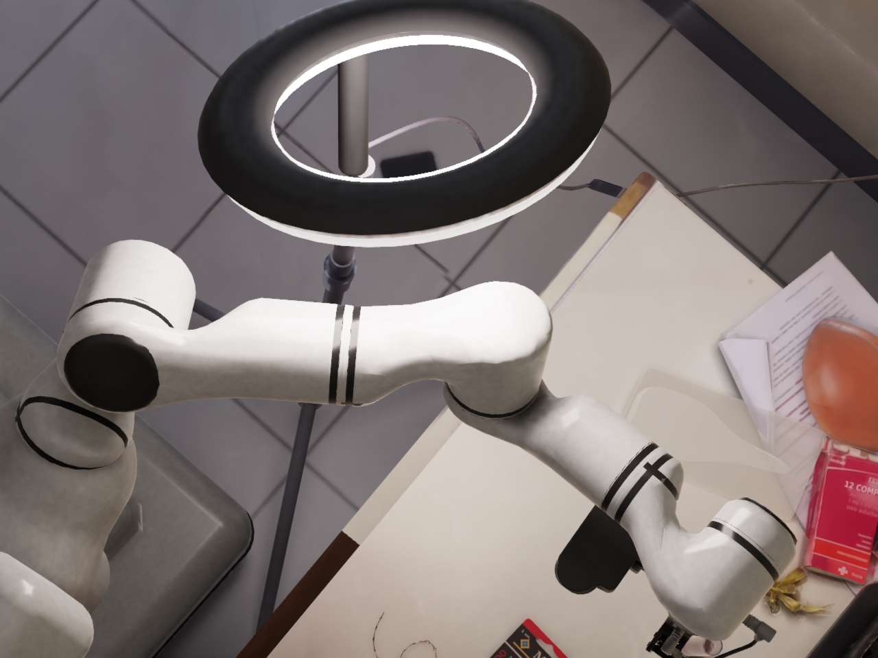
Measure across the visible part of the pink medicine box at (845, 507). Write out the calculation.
Actual span ≈ 12.9 cm
Endpoints: (835, 576), (855, 448)
Span in the image = √((855 − 835)² + (576 − 448)²) = 130 px
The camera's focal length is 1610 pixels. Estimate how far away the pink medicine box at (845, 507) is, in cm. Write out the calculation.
Distance = focal length × actual span ÷ span in the image = 1610 × 12.9 ÷ 130 = 159.8 cm
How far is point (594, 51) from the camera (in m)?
1.00
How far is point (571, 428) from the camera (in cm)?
107.2
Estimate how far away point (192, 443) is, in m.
2.46
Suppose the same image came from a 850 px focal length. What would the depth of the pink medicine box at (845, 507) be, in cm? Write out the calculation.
Distance = focal length × actual span ÷ span in the image = 850 × 12.9 ÷ 130 = 84.3 cm
